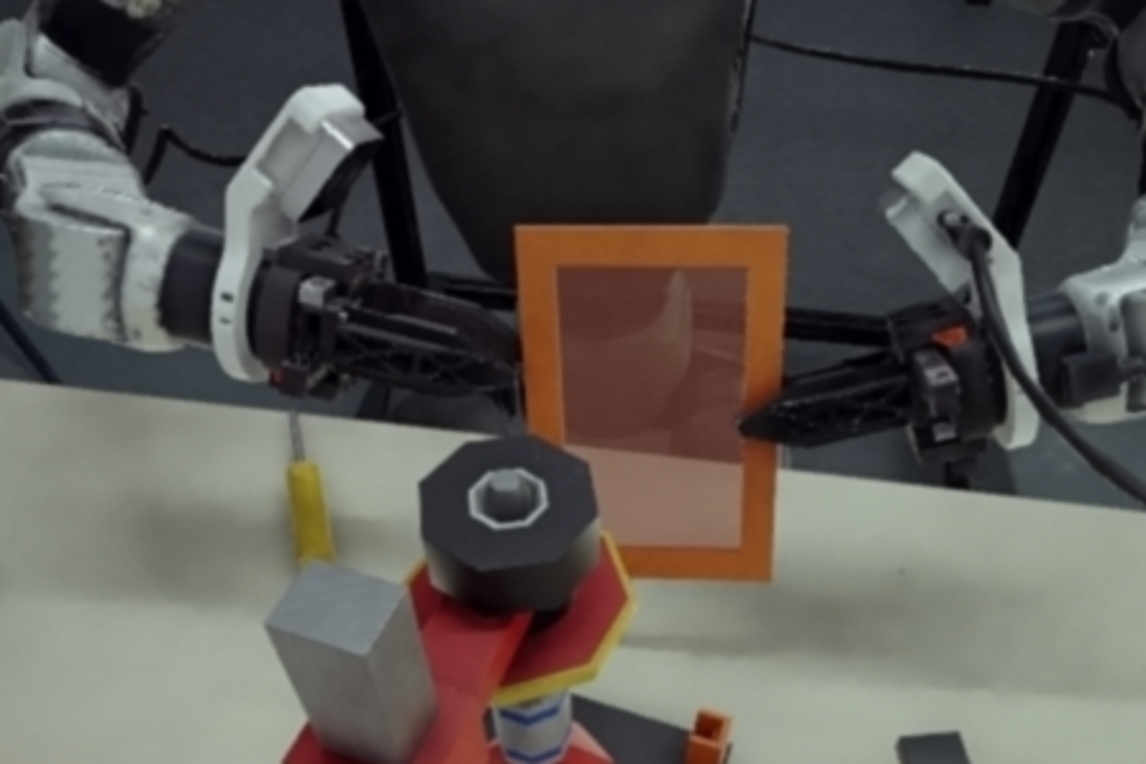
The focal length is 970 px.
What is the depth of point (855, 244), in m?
2.07
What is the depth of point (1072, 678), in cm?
48.6
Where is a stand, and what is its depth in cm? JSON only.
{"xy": [367, 706], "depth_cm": 18.2}
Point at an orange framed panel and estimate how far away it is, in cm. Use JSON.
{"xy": [611, 303], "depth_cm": 40.4}
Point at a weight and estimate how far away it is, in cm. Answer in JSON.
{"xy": [560, 478], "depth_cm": 25.1}
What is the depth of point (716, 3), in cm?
46.5
